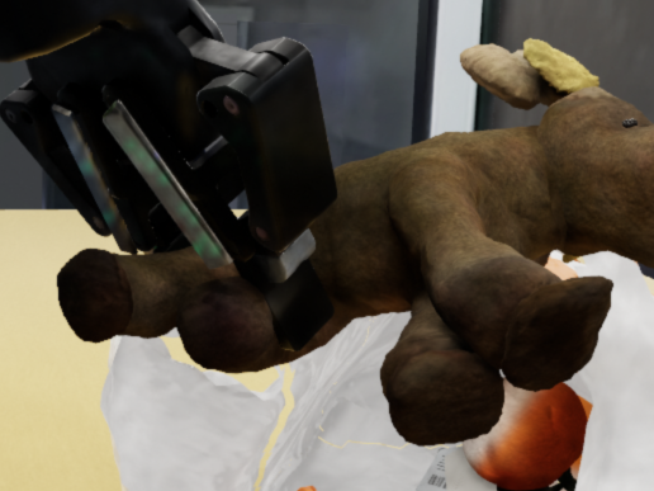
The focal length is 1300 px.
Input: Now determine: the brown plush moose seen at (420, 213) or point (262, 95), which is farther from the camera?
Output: the brown plush moose seen at (420, 213)
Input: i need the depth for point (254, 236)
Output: 15.2 inches
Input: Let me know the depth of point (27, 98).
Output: 16.9 inches
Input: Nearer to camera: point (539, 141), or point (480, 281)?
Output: point (480, 281)
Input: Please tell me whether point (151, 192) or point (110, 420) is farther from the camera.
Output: point (110, 420)
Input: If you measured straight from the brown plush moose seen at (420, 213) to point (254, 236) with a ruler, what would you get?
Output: 2.1 inches
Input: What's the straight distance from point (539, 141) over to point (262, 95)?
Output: 5.4 inches
